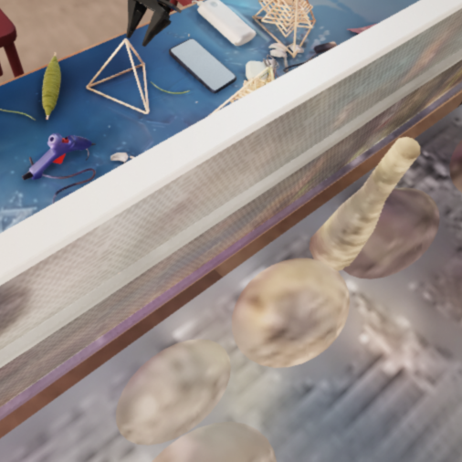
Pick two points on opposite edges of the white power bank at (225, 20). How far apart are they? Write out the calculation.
True span ~ 15.6 cm
Opposite edges: (204, 1), (248, 41)
Span in pixels = sqrt((248 - 204)**2 + (41 - 1)**2) = 59 px
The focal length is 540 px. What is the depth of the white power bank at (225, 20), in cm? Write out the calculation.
Depth = focal length * true span / span in pixels = 540 * 15.6 / 59 = 142.8 cm
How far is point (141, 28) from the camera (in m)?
1.34
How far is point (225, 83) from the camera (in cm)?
126.7
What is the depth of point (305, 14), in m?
1.33
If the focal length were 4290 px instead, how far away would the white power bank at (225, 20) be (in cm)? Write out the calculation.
Depth = focal length * true span / span in pixels = 4290 * 15.6 / 59 = 1134.3 cm
